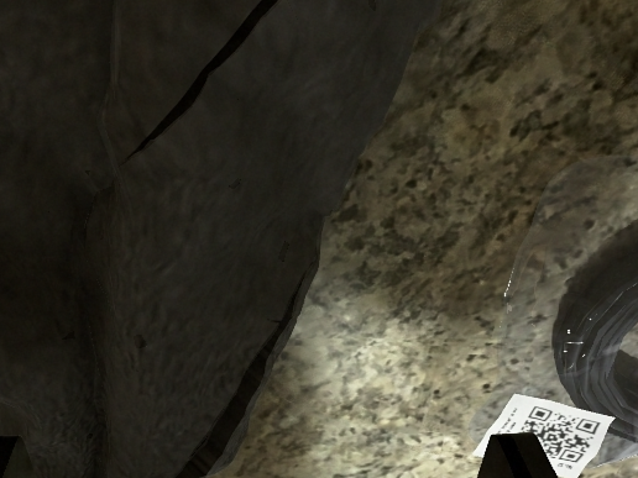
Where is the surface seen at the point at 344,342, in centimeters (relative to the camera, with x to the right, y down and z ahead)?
(1.2, 5.0, 28.7)

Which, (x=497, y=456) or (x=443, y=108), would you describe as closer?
(x=497, y=456)

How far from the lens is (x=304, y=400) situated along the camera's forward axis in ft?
1.004

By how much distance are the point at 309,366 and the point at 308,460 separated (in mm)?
70

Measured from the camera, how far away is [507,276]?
0.276 metres

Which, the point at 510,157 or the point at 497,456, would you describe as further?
the point at 510,157

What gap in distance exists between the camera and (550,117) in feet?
0.775

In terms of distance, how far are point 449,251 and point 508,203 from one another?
32 millimetres

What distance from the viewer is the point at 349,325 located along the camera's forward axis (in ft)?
0.925

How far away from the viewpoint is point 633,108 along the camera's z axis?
23.8cm

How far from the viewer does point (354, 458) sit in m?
0.334

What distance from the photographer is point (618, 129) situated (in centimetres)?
24.2

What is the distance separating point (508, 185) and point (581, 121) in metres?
0.036

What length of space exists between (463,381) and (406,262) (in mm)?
82

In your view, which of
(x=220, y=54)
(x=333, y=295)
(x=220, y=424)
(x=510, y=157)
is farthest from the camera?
(x=333, y=295)

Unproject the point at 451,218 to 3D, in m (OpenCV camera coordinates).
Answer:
(0.056, -0.009, 0.256)

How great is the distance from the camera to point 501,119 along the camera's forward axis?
23.4 cm

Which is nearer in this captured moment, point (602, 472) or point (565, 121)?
point (565, 121)

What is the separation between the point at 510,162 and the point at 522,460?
16.0cm

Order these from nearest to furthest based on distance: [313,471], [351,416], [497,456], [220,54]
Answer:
[497,456]
[220,54]
[351,416]
[313,471]

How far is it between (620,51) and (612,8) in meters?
0.017

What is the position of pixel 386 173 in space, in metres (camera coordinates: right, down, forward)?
(0.027, -0.027, 0.241)

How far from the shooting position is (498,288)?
10.98 inches
